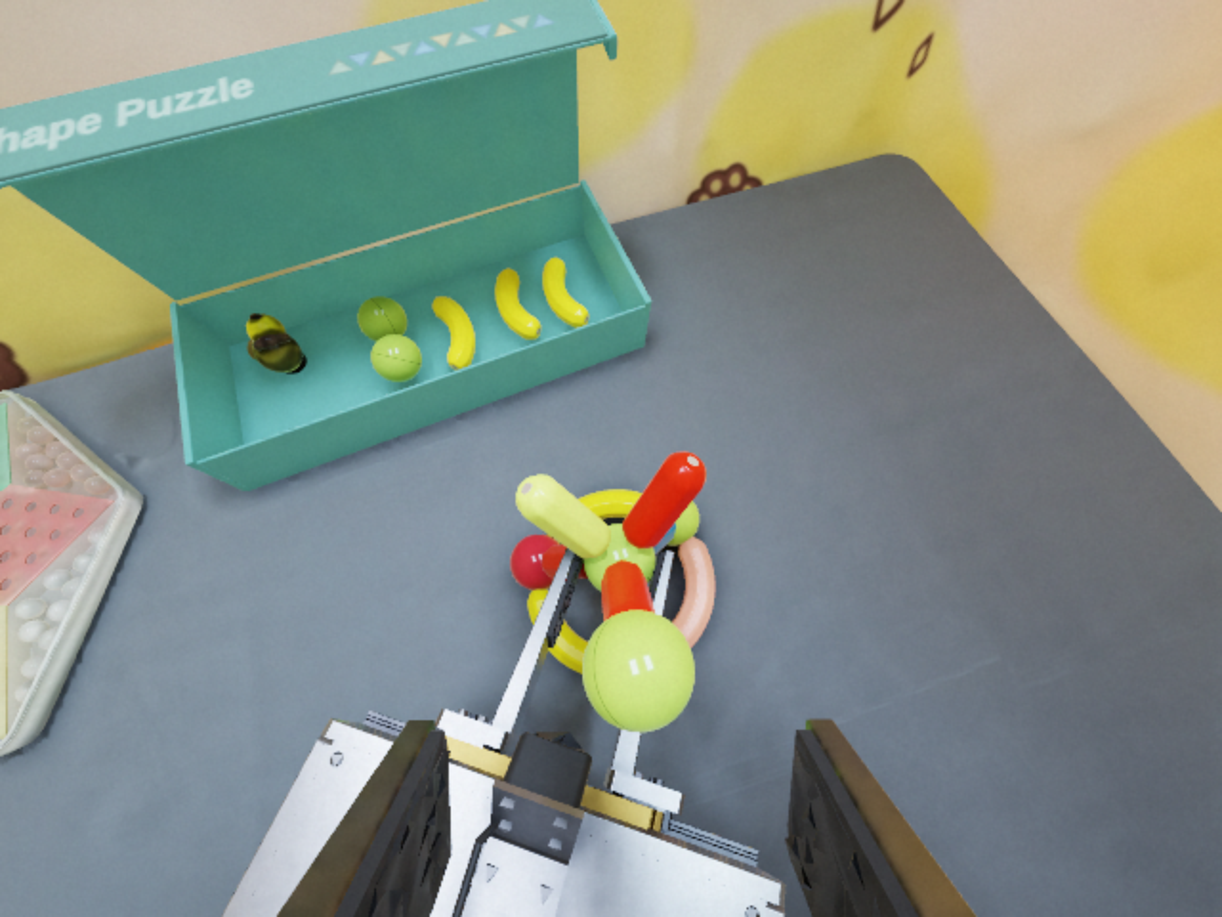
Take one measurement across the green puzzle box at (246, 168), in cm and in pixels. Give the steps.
Physical size ≈ 29.7 cm
Edges: (49, 213), (578, 95)
Apparent size = √((578 − 49)² + (213 − 95)²) = 542 px
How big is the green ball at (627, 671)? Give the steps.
Physical size ≈ 3.2 cm
Edges: (582, 671), (694, 671)
Apparent size = 694 − 582 = 112 px
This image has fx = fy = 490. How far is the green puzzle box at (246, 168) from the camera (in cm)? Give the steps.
Distance = focal length × physical size ÷ apparent size = 490 × 29.7 ÷ 542 = 26.9 cm
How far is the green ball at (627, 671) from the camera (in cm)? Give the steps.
Distance = focal length × physical size ÷ apparent size = 490 × 3.2 ÷ 112 = 14.0 cm
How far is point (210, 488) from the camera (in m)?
0.344
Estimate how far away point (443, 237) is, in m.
0.374
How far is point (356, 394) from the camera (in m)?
0.367
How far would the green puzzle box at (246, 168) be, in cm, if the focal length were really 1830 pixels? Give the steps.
Distance = focal length × physical size ÷ apparent size = 1830 × 29.7 ÷ 542 = 100.3 cm
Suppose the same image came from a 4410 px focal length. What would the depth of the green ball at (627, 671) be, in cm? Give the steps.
Distance = focal length × physical size ÷ apparent size = 4410 × 3.2 ÷ 112 = 126.0 cm
